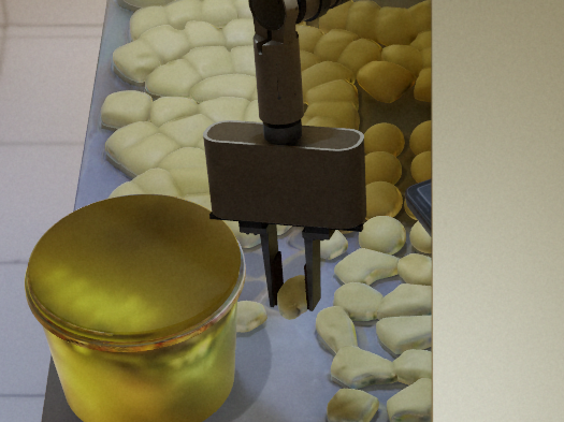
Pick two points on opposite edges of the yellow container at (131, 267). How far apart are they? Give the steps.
Physical span ≈ 21.0 cm
Endpoints: (29, 267), (239, 267)
Span in the image = 239 - 29 = 210 px
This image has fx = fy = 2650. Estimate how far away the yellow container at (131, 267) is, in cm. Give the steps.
Depth = focal length · physical span / span in the image = 2650 · 21.0 / 210 = 265.0 cm
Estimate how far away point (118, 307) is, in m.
2.576
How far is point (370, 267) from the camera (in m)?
2.806
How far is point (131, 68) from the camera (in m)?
3.104
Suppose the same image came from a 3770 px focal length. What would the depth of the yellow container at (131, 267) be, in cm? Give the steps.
Depth = focal length · physical span / span in the image = 3770 · 21.0 / 210 = 377.0 cm
